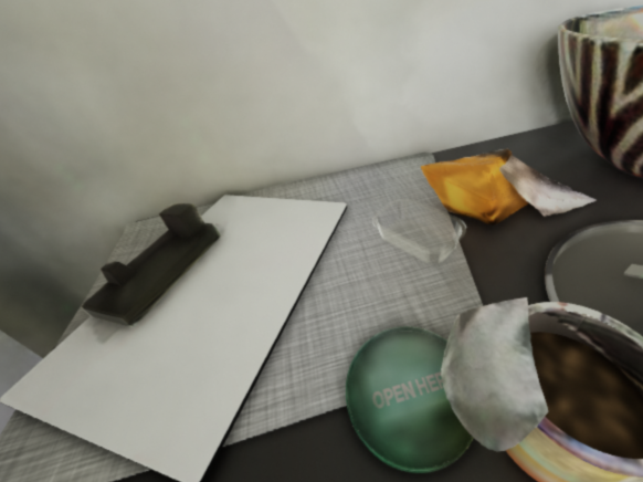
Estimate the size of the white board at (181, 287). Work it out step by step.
Actual size: about 30.1 cm
Edge pixels: (99, 446), (229, 195)
Size in pixels = sqrt((229 - 99)^2 + (446 - 195)^2) = 283 px
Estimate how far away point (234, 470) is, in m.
0.187
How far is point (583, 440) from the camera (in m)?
0.155
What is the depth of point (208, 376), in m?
0.229
